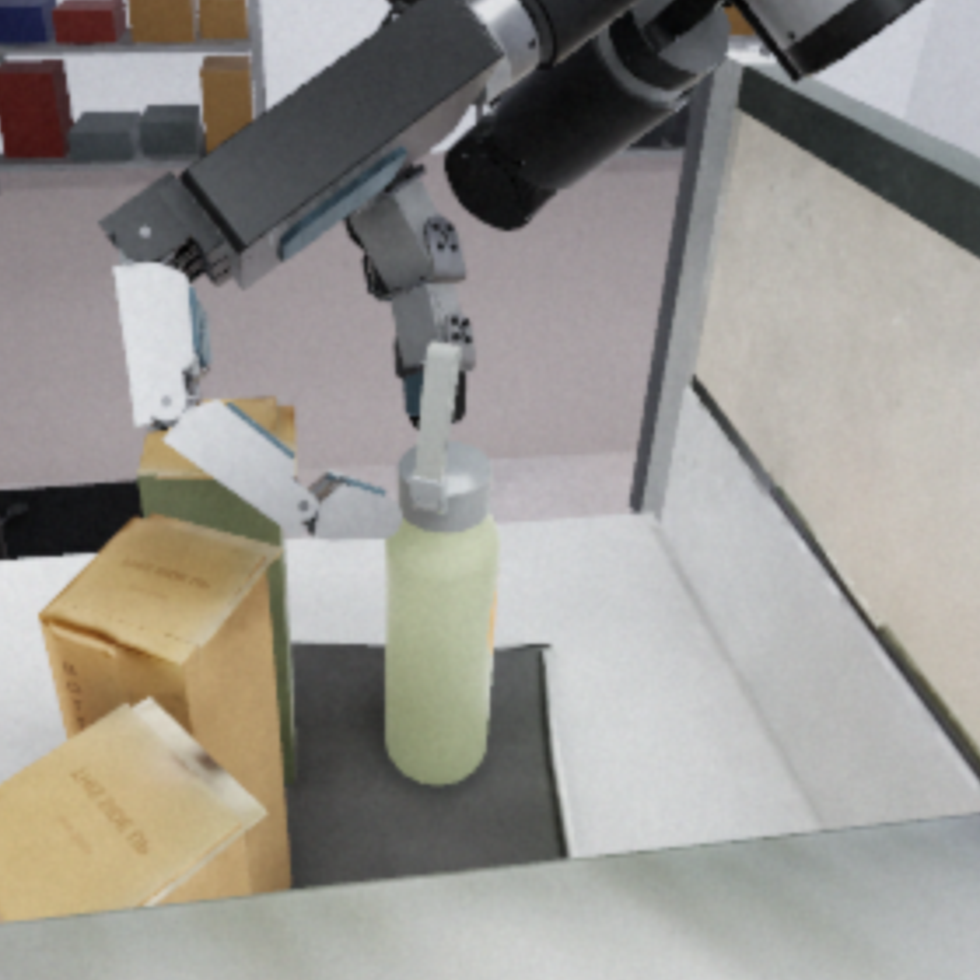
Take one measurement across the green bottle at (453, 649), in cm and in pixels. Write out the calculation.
True size ≈ 5.5 cm
Edge pixels: (385, 649), (492, 649)
Size in pixels = 492 - 385 = 107 px
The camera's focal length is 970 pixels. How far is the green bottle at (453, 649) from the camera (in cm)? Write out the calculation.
Distance from the camera = focal length · true size / size in pixels = 970 · 5.5 / 107 = 49.9 cm
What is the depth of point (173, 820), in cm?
28.3
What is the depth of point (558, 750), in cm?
56.0
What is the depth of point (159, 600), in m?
0.36
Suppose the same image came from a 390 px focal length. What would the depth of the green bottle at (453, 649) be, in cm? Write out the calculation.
Distance from the camera = focal length · true size / size in pixels = 390 · 5.5 / 107 = 20.0 cm
